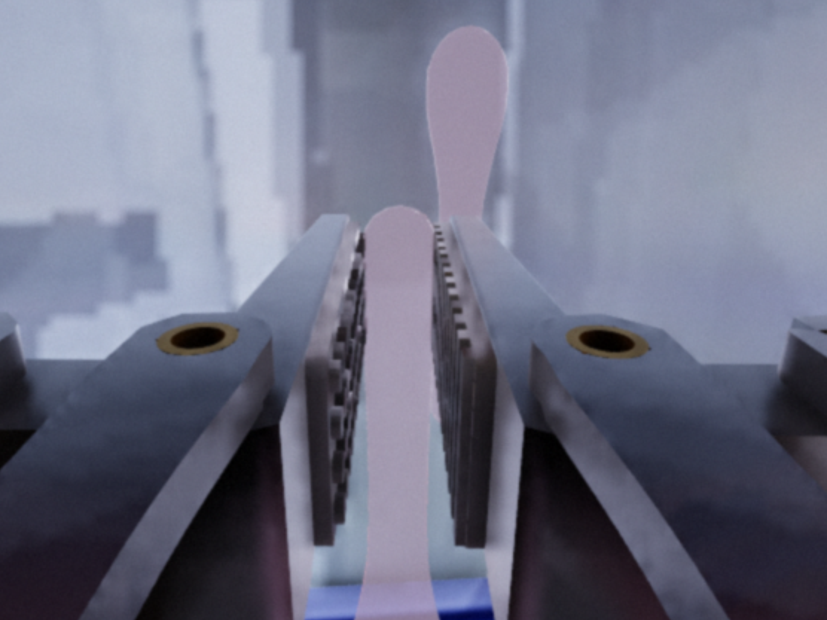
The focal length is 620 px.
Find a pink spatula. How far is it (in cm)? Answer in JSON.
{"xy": [464, 81], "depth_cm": 16.5}
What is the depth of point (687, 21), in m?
0.148
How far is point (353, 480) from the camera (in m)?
0.213
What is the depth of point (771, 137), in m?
0.151
